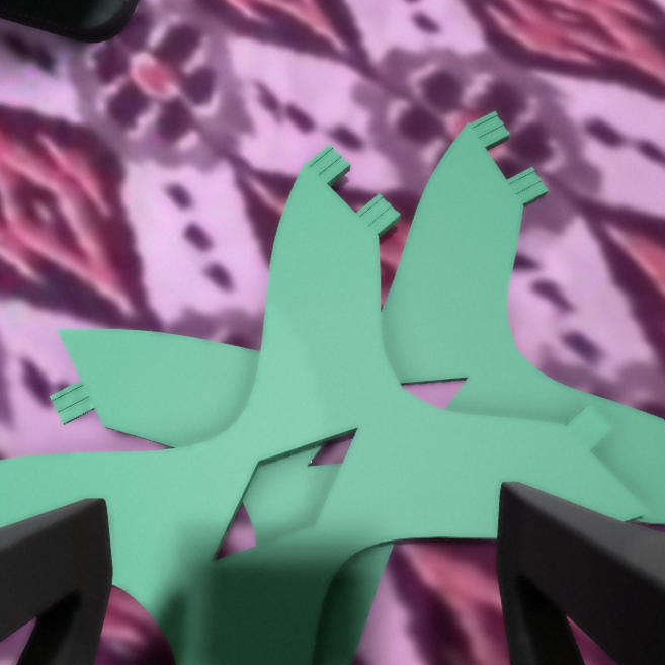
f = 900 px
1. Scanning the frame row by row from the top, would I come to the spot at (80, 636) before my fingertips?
no
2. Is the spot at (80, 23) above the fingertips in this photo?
yes
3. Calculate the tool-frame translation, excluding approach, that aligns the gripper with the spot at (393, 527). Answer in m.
right by 0.018 m / down by 0.046 m
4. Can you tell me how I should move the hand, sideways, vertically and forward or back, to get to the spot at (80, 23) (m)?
left by 0.070 m / up by 0.069 m / forward by 0.158 m
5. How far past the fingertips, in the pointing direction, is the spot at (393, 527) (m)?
0.076 m
